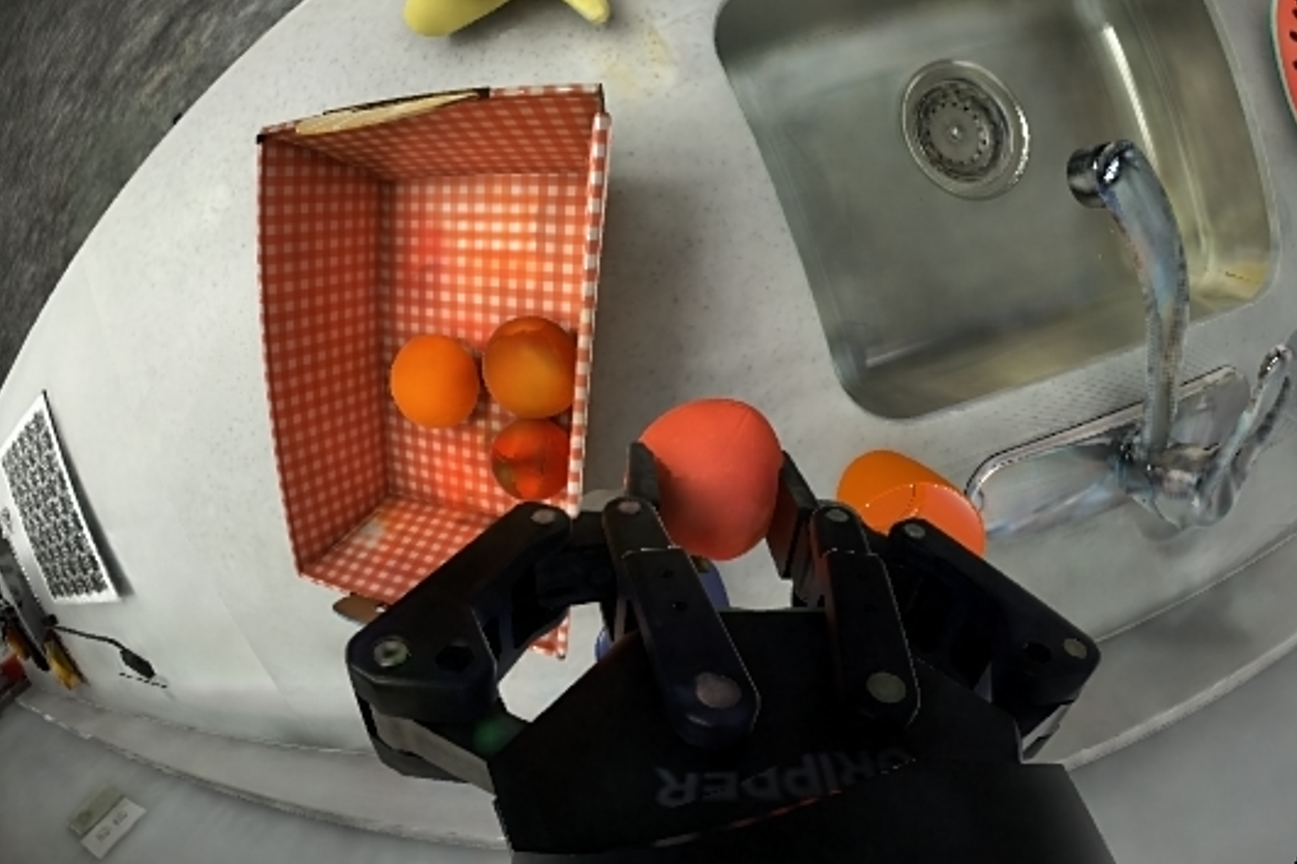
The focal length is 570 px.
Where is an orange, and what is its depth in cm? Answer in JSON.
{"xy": [431, 363], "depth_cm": 31.1}
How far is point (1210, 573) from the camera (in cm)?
24.1
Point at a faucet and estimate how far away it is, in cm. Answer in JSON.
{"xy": [1097, 458], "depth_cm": 24.0}
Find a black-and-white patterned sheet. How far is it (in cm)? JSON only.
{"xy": [64, 578], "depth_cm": 64.8}
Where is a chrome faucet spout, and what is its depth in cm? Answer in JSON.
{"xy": [1136, 201], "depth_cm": 10.6}
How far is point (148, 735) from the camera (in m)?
0.685
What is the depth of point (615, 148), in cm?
28.2
